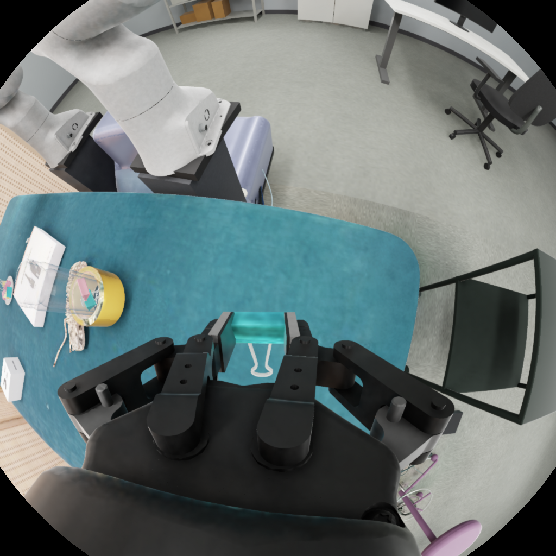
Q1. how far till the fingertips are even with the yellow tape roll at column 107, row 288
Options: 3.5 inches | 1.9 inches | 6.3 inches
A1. 6.3 inches

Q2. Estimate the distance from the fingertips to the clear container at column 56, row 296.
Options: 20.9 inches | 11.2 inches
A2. 11.2 inches

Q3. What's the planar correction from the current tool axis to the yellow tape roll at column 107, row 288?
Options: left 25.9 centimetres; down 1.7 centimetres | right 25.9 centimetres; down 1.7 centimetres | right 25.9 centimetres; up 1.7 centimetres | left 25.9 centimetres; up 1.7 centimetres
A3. left 25.9 centimetres; down 1.7 centimetres

